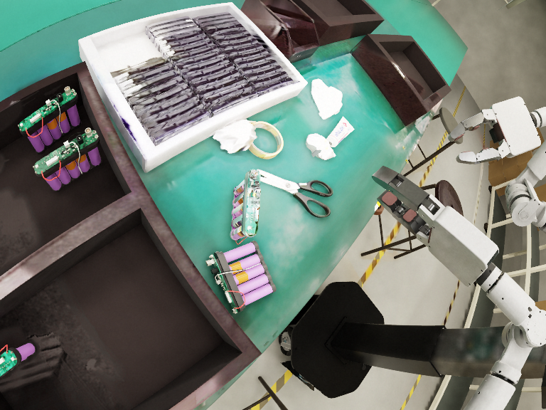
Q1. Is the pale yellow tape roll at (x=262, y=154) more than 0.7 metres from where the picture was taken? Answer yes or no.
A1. No.

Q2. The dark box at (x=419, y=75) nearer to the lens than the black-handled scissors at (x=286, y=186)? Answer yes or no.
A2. No.

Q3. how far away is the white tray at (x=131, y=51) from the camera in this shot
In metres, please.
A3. 0.483

